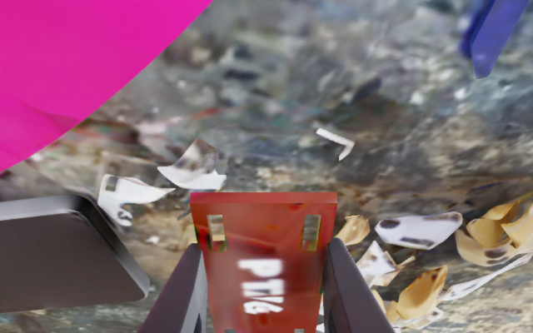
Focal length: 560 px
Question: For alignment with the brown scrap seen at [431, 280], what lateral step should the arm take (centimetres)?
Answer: 7.4cm right.

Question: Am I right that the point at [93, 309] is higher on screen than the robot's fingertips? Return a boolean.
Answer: False.

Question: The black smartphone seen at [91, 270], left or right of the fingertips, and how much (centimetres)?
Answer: 7.6cm left.

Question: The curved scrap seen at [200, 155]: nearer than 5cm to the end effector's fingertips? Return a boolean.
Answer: False

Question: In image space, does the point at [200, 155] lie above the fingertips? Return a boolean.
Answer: True.

